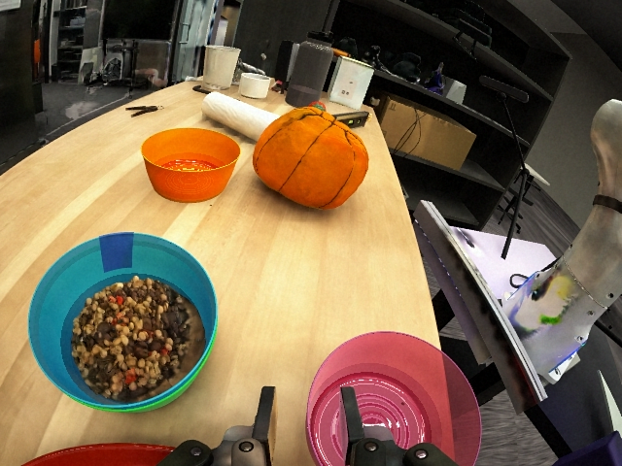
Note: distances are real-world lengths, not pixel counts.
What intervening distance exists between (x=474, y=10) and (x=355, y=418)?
186.4cm

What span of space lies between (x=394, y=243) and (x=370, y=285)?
3.61 inches

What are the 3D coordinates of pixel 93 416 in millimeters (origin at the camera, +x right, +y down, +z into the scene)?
(-137, 116, 118)

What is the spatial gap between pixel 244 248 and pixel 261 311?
0.07 m

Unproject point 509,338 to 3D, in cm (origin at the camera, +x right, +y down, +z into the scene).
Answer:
(27.3, 14.5, 31.1)

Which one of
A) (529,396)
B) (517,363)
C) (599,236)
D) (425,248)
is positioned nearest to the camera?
(599,236)

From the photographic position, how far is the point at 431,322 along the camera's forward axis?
0.26 metres

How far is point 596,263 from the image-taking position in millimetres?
228

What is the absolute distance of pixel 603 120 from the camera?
211 millimetres

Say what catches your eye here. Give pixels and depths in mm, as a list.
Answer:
- orange bowl (181, 172): 260 mm
- dark grey water bottle (301, 81): 662 mm
- white roll (236, 118): 449 mm
- orange ball (296, 147): 294 mm

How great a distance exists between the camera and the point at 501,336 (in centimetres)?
31.9

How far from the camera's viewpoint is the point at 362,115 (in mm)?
682

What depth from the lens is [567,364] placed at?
30.8 cm

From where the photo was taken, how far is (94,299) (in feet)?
0.53

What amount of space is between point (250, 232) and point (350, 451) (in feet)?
0.77

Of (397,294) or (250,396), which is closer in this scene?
(250,396)

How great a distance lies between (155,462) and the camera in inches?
3.90

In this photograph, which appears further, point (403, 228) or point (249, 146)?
point (249, 146)
